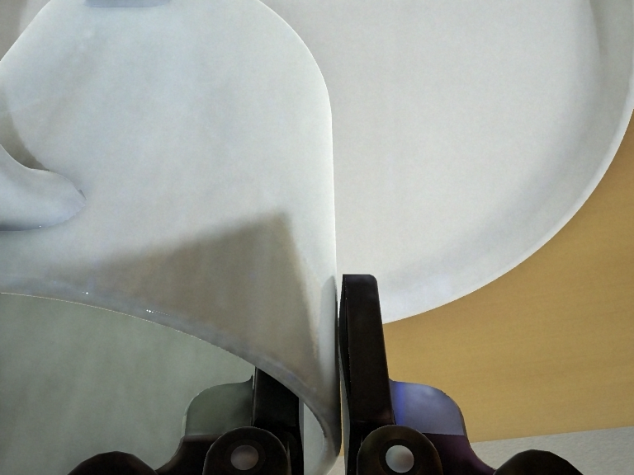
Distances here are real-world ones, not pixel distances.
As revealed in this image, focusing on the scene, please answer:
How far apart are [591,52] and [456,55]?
4.1 centimetres

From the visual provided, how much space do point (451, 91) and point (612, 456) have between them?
51.7cm

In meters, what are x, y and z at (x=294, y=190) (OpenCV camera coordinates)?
(-0.004, -0.008, 0.123)

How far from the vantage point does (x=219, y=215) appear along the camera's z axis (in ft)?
0.341

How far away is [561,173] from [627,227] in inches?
2.39

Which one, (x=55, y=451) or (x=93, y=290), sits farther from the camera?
(x=55, y=451)

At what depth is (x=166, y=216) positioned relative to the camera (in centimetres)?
9.8

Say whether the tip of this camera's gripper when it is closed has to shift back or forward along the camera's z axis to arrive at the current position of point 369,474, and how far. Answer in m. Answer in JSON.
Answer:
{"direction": "back", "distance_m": 0.046}

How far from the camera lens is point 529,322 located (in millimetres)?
348

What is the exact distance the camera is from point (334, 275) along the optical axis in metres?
0.133

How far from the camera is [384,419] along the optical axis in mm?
107

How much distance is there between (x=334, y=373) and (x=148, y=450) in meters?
0.069

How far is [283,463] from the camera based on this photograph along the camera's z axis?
3.82 inches

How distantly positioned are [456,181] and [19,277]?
0.197 metres

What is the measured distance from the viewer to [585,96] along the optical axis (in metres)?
0.221

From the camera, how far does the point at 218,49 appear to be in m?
0.131

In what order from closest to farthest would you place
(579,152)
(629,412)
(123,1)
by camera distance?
(123,1)
(579,152)
(629,412)

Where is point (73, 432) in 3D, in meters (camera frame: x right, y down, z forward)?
(-0.058, 0.046, 0.160)

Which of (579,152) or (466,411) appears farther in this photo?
(466,411)

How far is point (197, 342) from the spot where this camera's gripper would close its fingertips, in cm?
5.0

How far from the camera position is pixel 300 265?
0.114 m

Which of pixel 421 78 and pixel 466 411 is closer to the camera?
pixel 421 78

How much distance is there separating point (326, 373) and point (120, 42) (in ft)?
0.231

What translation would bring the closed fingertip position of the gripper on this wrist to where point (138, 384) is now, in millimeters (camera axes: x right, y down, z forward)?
(-46, 22, 30)

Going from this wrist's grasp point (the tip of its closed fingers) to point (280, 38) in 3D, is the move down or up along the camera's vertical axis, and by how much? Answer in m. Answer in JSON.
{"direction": "up", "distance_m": 0.059}

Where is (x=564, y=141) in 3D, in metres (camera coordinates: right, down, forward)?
(0.087, -0.034, 0.238)

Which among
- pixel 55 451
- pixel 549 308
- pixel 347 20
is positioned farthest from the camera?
pixel 549 308
